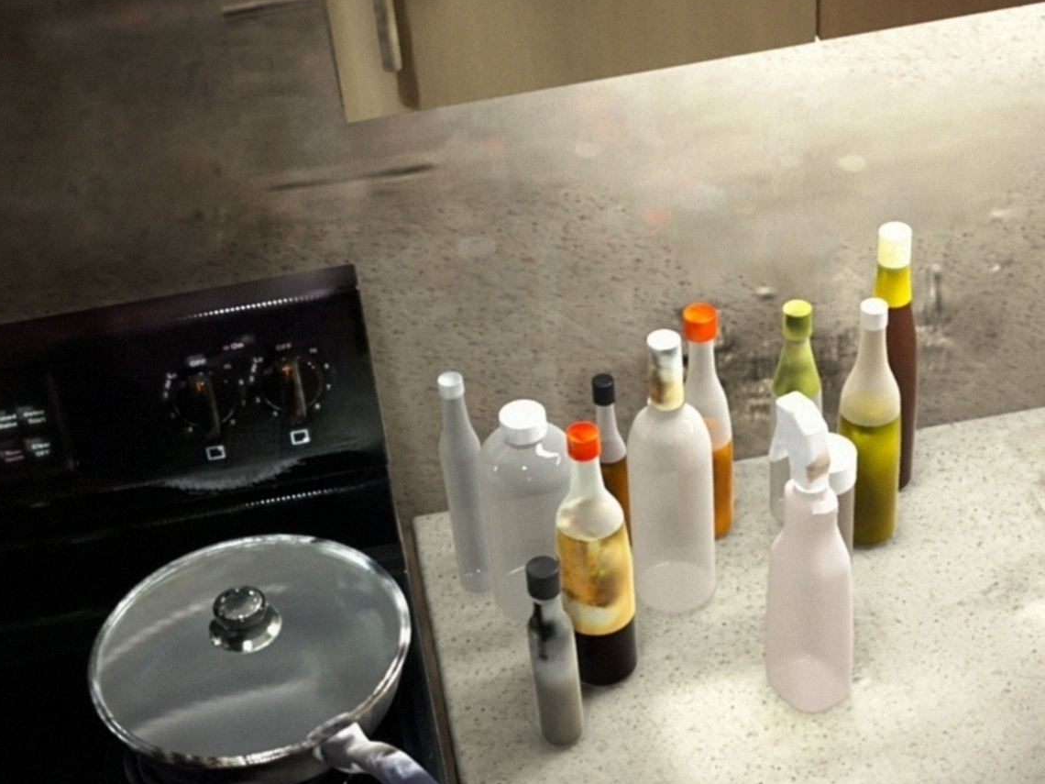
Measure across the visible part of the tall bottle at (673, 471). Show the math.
Real size ≈ 7.2 cm
Edges: (627, 473), (712, 470)
Size in pixels = √((712 - 627)² + (473 - 470)²) = 85 px
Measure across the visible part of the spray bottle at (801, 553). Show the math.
Real size ≈ 6.2 cm
Edges: (770, 553), (847, 553)
Size in pixels = 847 - 770 = 77 px
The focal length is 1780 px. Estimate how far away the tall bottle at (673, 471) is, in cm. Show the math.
Distance from the camera = focal length × real size / size in pixels = 1780 × 7.2 / 85 = 150.8 cm
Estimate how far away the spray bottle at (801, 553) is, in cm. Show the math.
Distance from the camera = focal length × real size / size in pixels = 1780 × 6.2 / 77 = 143.3 cm
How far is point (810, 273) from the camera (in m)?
1.640
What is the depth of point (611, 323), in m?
1.644
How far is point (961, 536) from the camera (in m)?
1.650
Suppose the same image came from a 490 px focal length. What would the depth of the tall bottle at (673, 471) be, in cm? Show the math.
Distance from the camera = focal length × real size / size in pixels = 490 × 7.2 / 85 = 41.5 cm
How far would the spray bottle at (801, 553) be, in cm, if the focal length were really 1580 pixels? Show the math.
Distance from the camera = focal length × real size / size in pixels = 1580 × 6.2 / 77 = 127.2 cm
